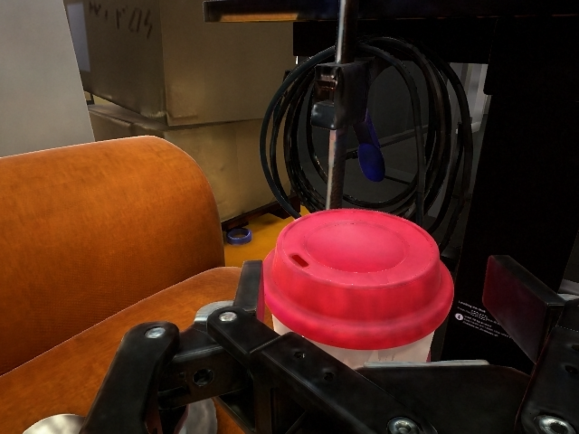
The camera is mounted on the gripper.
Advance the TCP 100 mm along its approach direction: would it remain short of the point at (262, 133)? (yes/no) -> Yes
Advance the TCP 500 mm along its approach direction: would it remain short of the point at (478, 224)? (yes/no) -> No
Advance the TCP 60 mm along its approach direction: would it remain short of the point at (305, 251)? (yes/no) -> No
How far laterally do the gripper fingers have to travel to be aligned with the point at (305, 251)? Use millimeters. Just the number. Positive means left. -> 25
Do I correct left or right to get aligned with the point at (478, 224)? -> right
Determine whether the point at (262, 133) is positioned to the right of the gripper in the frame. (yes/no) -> No
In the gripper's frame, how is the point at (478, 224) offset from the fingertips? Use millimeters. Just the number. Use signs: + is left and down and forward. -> -133, 44, 181
